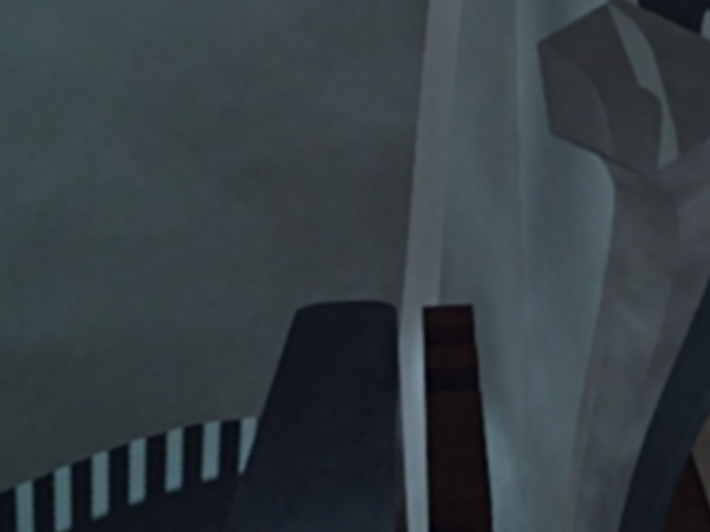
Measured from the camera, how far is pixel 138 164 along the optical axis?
0.084 m

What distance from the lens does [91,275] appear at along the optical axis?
0.089 m

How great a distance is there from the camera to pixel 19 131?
80 mm

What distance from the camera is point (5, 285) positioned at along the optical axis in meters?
0.088

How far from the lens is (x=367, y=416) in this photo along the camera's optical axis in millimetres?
61

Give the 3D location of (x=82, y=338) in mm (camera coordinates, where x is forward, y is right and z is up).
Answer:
(93, -14, -4)

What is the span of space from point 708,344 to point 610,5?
0.016 m

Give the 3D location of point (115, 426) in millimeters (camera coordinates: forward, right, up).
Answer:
(100, -13, -9)

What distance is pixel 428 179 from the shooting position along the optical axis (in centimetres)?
9.6

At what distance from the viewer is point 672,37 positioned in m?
0.020

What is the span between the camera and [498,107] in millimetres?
77

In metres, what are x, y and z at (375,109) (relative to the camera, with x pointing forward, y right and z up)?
(0.086, 0.001, 0.008)

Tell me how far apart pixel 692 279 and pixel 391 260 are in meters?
0.067

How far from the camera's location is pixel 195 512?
0.304 feet
